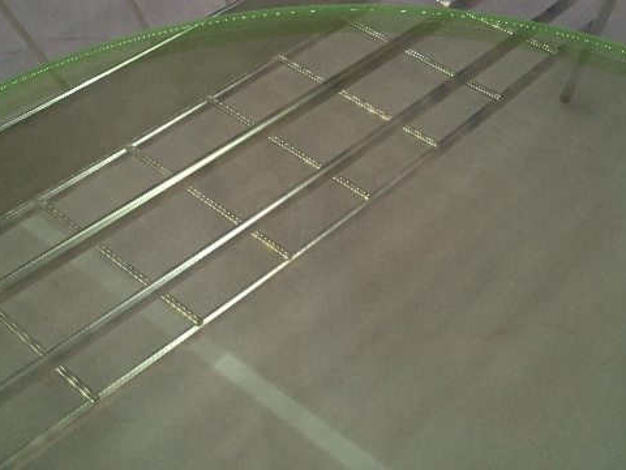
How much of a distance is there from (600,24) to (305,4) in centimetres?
16.4

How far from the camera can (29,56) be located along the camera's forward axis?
0.358 metres

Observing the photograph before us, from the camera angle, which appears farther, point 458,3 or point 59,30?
point 59,30

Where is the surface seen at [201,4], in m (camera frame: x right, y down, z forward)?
(-0.045, -0.093, 0.382)

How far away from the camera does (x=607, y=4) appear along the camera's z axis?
0.964 feet

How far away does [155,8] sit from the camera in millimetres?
381

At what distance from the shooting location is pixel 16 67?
1.158 ft

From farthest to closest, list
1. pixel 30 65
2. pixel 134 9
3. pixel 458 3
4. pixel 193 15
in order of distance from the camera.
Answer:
pixel 193 15
pixel 30 65
pixel 134 9
pixel 458 3

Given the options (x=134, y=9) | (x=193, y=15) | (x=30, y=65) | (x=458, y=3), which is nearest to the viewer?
(x=458, y=3)

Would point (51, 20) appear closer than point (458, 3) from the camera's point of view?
No

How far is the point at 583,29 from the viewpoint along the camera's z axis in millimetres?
305

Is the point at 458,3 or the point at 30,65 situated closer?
the point at 458,3

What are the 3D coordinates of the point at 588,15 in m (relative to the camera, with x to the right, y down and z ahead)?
(0.107, -0.085, 0.368)

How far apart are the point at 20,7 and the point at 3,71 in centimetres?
4.7

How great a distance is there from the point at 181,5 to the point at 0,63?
7.5 centimetres

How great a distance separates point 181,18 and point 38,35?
0.056 meters

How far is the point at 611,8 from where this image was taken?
294mm

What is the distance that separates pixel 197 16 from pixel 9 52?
0.241 ft

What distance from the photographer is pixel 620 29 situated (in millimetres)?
360

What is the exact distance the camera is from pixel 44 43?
1.195 feet

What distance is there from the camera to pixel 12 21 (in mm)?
237

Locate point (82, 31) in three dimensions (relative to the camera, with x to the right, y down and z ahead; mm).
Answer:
(-90, -79, 370)
